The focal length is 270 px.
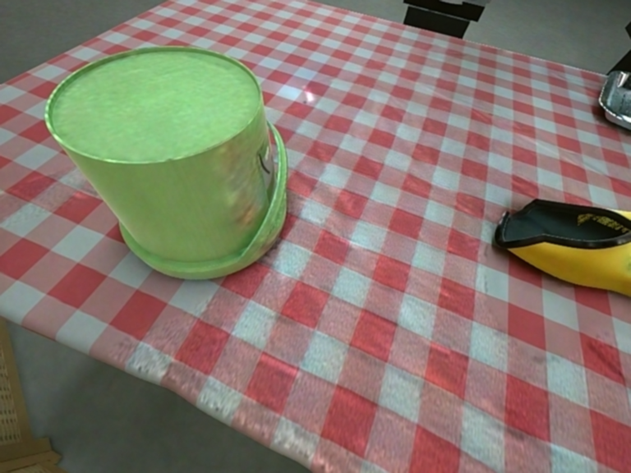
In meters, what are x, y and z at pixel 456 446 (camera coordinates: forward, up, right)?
(0.179, -0.142, 0.095)

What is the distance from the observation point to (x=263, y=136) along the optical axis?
0.583 ft

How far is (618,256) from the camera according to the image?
225 mm

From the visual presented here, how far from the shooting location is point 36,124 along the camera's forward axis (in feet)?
1.010

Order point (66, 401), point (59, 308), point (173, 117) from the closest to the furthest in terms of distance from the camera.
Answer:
point (173, 117), point (59, 308), point (66, 401)

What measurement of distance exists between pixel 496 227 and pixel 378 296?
0.153 metres

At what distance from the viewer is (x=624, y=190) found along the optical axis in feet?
1.072

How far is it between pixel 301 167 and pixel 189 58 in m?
0.144

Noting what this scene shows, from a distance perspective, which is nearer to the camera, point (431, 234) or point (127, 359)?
point (127, 359)

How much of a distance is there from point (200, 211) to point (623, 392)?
341 mm

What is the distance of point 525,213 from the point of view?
0.935 ft

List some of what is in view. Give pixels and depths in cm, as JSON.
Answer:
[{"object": "green plastic bucket", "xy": [168, 125], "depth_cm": 15.2}]

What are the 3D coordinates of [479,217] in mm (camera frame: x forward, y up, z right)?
(286, 21, 177)

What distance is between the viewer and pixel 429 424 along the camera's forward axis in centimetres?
18.4

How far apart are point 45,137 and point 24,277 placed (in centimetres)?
18.0

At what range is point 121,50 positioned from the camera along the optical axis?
405mm

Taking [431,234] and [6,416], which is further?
[6,416]

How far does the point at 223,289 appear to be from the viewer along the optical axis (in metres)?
0.223
